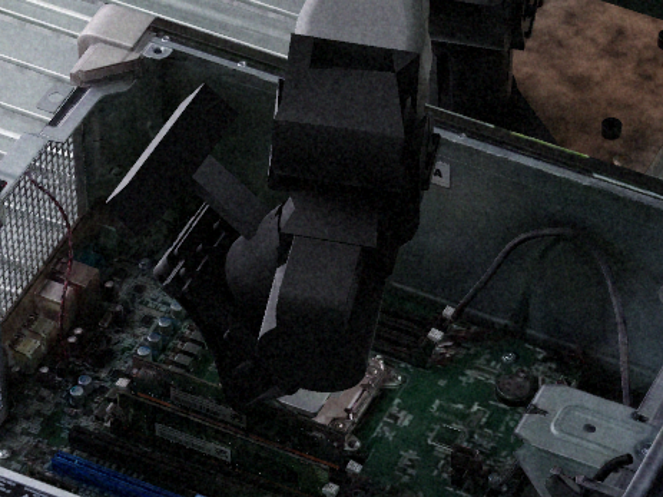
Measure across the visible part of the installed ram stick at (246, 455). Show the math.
True size ≈ 12.9 cm
Edges: (120, 409), (325, 484)
Size in pixels = √((325 - 120)² + (484 - 409)²) = 218 px
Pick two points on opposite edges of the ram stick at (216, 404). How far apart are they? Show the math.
True size ≈ 12.8 cm
Edges: (136, 375), (340, 450)
Size in pixels = √((340 - 136)² + (450 - 375)²) = 217 px
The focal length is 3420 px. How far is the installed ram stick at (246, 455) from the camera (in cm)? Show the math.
Distance = focal length · true size / size in pixels = 3420 · 12.9 / 218 = 202.4 cm
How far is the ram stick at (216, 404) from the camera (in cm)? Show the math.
Distance = focal length · true size / size in pixels = 3420 · 12.8 / 217 = 201.7 cm
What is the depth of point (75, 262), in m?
2.014
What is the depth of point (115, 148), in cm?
200.5
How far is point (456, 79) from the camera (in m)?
2.106
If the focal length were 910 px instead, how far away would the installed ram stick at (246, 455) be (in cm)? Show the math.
Distance = focal length · true size / size in pixels = 910 · 12.9 / 218 = 53.8 cm
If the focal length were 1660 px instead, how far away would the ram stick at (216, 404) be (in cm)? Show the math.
Distance = focal length · true size / size in pixels = 1660 · 12.8 / 217 = 97.9 cm
